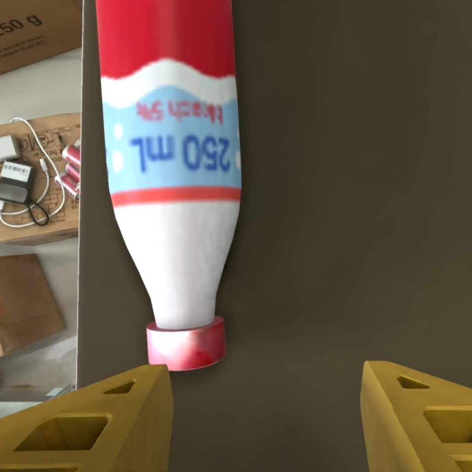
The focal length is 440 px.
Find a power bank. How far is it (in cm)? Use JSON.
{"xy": [23, 178], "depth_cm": 90.0}
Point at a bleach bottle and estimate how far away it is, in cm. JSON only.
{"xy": [163, 232], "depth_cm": 13.3}
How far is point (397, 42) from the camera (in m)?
0.168
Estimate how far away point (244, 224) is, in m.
0.170
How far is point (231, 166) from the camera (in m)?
0.141
